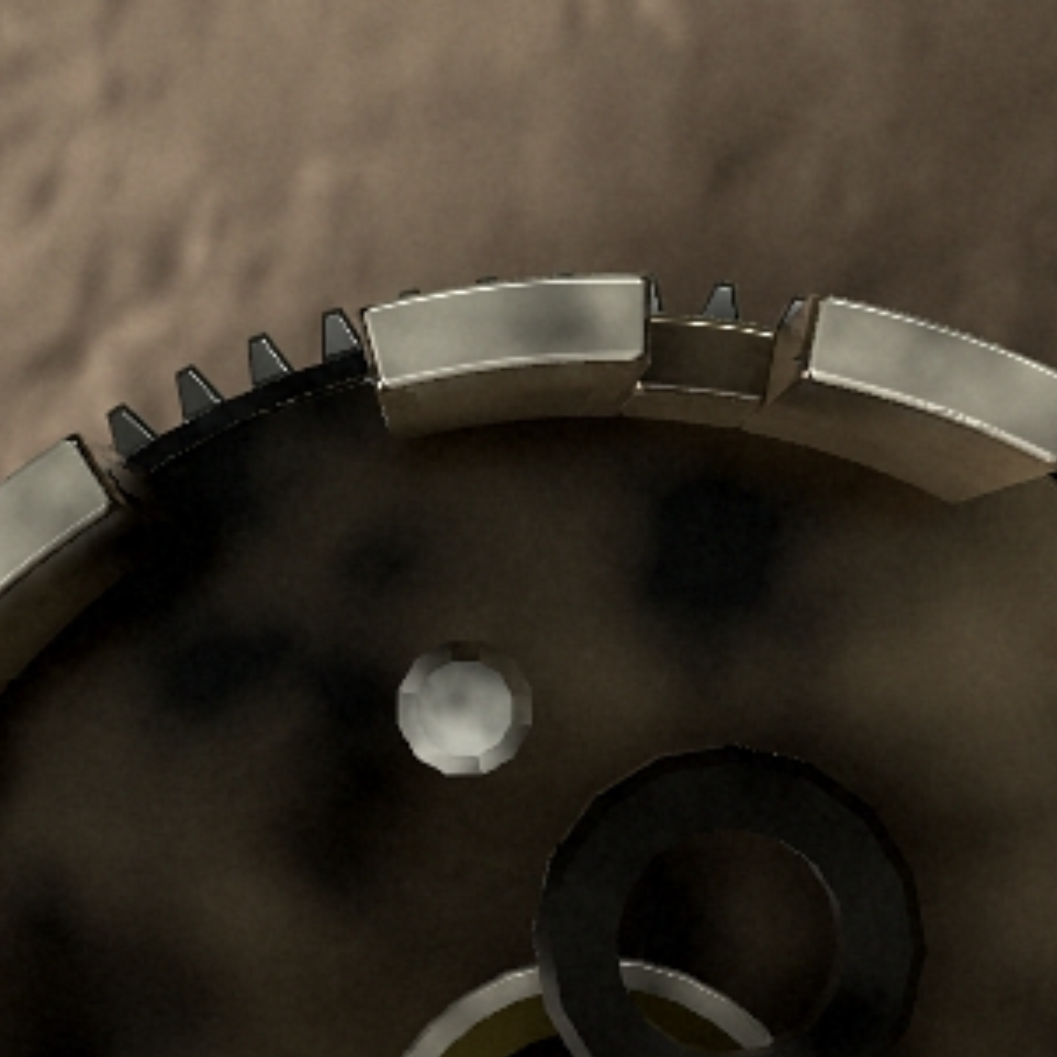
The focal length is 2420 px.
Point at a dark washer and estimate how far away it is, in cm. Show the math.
Pixel: (586, 929)
Opposite edges: (539, 898), (920, 986)
Apparent size = sqrt((920 - 539)**2 + (986 - 898)**2) = 391 px
Physical size ~ 2.4 cm
Depth = focal length * physical size / apparent size = 2420 * 2.4 / 391 = 14.9 cm
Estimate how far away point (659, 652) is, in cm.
15.2
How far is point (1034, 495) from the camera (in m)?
0.152
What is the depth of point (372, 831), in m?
0.152
